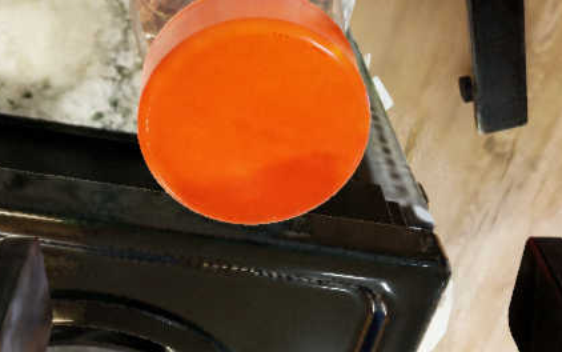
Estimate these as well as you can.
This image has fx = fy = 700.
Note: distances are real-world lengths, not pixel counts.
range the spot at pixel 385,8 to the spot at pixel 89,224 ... 99.8 cm
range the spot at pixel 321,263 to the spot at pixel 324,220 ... 2.2 cm
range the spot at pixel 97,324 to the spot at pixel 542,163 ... 123.3 cm
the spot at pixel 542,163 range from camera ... 139.7 cm
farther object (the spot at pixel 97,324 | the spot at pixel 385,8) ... The spot at pixel 385,8
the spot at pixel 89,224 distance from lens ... 28.3 cm
